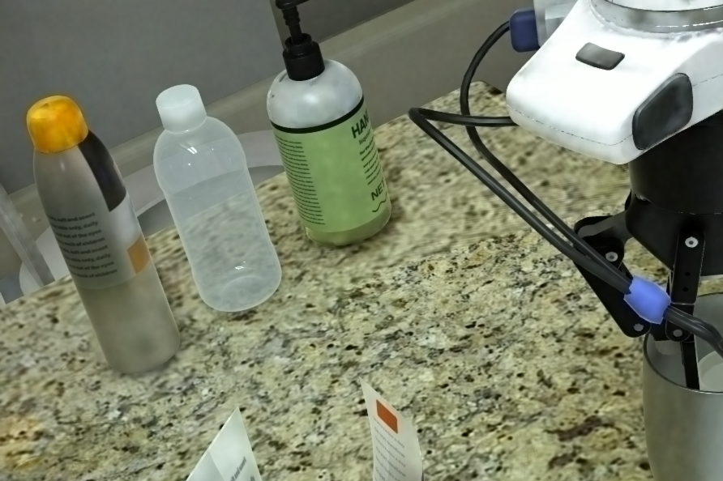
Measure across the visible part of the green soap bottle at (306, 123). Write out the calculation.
True size ~ 6.6 cm
Edges: (273, 132), (366, 108)
Size in the image = sqrt((366 - 273)**2 + (132 - 108)**2) = 96 px
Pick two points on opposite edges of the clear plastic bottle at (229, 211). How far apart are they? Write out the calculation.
True size ~ 5.8 cm
Edges: (176, 229), (258, 202)
Size in the image = sqrt((258 - 176)**2 + (229 - 202)**2) = 86 px
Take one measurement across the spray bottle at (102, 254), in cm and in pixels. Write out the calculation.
True size ~ 5.2 cm
Edges: (68, 268), (144, 239)
Size in the image = sqrt((144 - 68)**2 + (268 - 239)**2) = 81 px
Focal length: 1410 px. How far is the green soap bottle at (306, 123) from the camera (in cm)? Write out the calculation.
Depth = focal length * true size / size in the image = 1410 * 6.6 / 96 = 96.9 cm
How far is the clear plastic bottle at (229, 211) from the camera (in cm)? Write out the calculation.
Depth = focal length * true size / size in the image = 1410 * 5.8 / 86 = 95.1 cm
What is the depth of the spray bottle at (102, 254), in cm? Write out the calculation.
Depth = focal length * true size / size in the image = 1410 * 5.2 / 81 = 90.5 cm
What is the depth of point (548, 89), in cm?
56.2
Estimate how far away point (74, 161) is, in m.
0.860
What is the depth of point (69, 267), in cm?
90.9
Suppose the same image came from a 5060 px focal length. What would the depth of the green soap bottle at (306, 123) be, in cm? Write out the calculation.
Depth = focal length * true size / size in the image = 5060 * 6.6 / 96 = 347.9 cm
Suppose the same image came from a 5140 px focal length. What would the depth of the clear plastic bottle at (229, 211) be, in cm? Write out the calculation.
Depth = focal length * true size / size in the image = 5140 * 5.8 / 86 = 346.7 cm
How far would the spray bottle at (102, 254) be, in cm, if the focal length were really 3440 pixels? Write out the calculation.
Depth = focal length * true size / size in the image = 3440 * 5.2 / 81 = 220.8 cm
